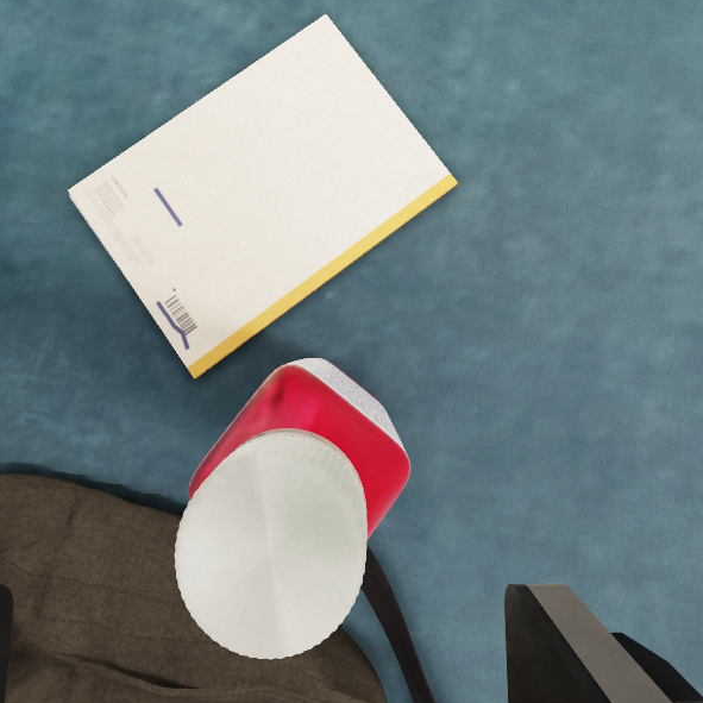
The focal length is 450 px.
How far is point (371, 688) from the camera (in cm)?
22.7
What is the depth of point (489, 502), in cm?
26.9
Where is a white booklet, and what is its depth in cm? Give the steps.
Pixel: (331, 158)
Edge pixels: (130, 285), (388, 95)
Size in pixels = √((388 - 130)² + (285 - 95)²) = 320 px
Physical size ≈ 20.6 cm
Distance from the camera = focal length × physical size / size in pixels = 450 × 20.6 / 320 = 29.0 cm
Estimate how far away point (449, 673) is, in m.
0.26
